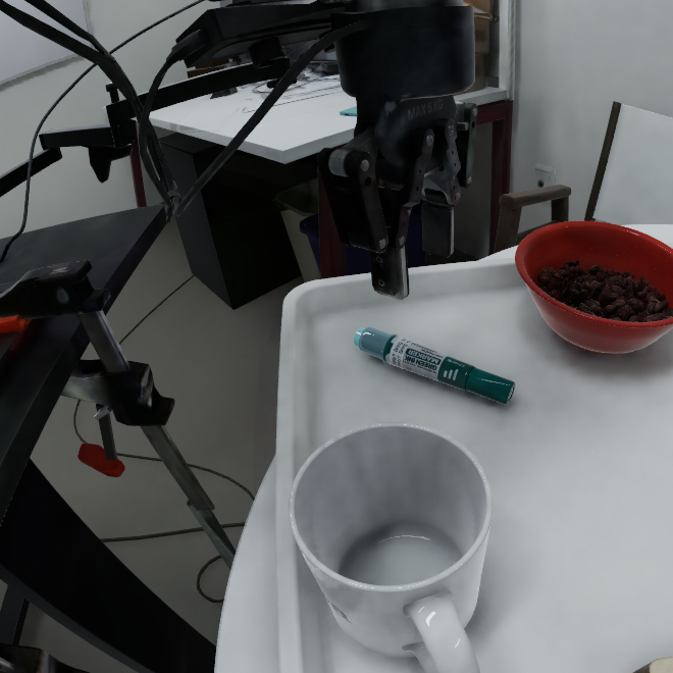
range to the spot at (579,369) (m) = 0.35
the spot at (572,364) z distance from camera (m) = 0.36
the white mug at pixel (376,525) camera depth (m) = 0.26
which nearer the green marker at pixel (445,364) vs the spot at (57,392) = spot at (57,392)
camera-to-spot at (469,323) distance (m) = 0.42
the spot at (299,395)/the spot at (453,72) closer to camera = spot at (453,72)
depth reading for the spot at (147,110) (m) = 0.26
